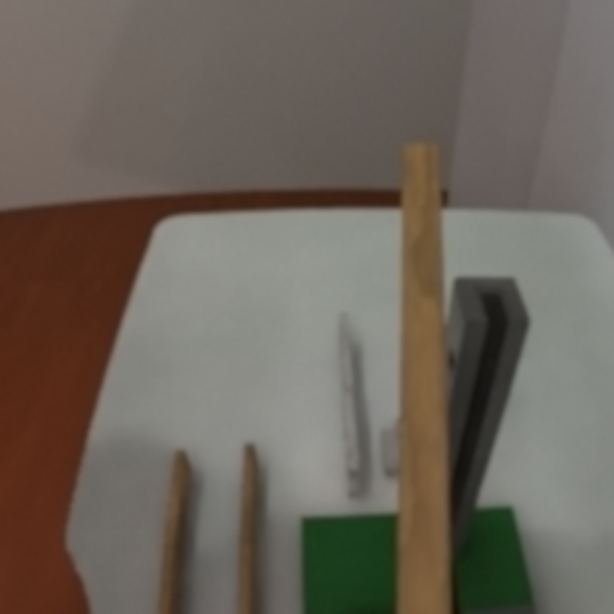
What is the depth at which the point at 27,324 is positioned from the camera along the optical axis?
1.706 m

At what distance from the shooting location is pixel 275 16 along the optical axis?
1791mm

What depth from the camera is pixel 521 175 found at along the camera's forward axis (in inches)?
36.84

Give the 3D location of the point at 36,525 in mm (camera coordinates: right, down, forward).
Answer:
(-610, 455, 1193)

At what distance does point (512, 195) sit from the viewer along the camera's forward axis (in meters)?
0.989

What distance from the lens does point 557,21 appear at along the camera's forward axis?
74.0 cm

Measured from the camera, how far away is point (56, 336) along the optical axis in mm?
1658

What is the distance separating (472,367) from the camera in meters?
0.232

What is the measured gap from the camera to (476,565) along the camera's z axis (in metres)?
0.334

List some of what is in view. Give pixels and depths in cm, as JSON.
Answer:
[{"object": "trellis", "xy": [349, 416], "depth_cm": 40.0}, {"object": "board", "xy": [423, 548], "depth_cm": 7.6}]

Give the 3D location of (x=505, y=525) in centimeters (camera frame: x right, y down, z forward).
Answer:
(12.5, 13.9, 35.4)
